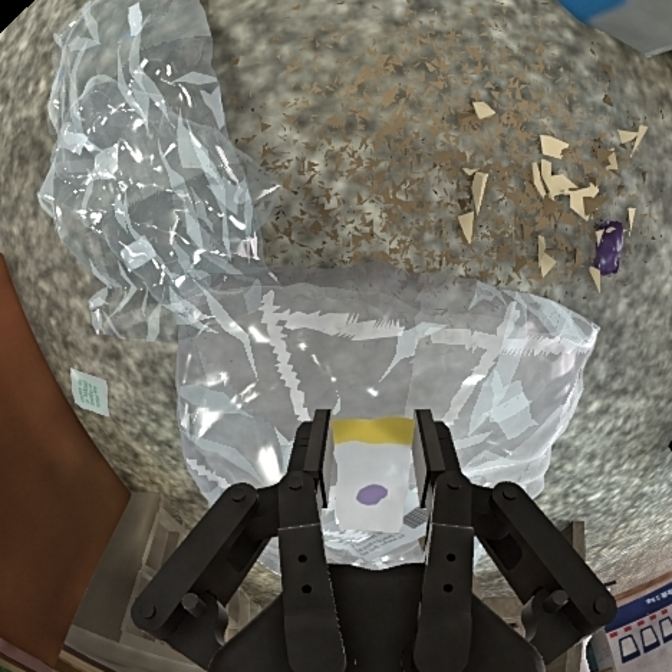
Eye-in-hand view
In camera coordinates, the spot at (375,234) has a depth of 18.8 centimeters.
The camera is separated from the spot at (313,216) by 18.6 centimeters.
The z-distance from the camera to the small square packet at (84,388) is 25.6 centimeters.
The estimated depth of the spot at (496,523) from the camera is 9.1 centimeters.
